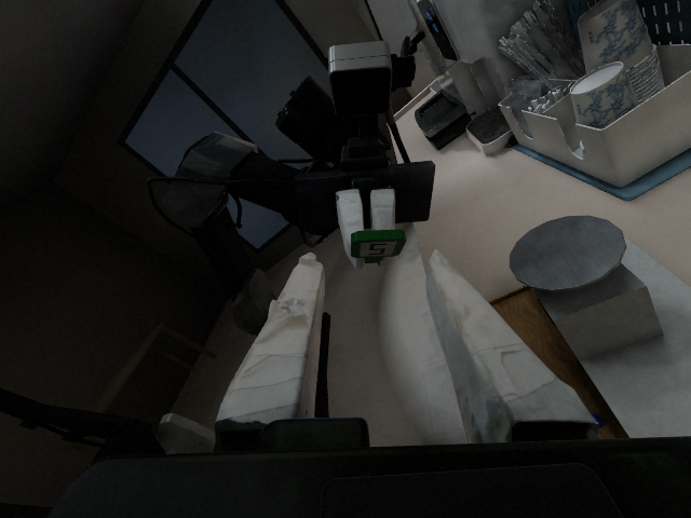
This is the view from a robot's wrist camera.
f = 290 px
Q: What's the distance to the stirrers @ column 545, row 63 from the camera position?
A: 49.0 cm
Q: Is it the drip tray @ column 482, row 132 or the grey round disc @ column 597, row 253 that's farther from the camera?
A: the drip tray
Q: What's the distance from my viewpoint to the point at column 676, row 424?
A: 20.6 cm
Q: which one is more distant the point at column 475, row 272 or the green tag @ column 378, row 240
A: the point at column 475, row 272
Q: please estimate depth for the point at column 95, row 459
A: 29.0 cm
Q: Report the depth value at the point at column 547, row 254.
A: 23.7 cm
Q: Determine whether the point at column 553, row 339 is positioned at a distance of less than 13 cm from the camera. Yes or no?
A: no
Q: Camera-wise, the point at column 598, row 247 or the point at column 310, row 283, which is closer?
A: the point at column 310, row 283
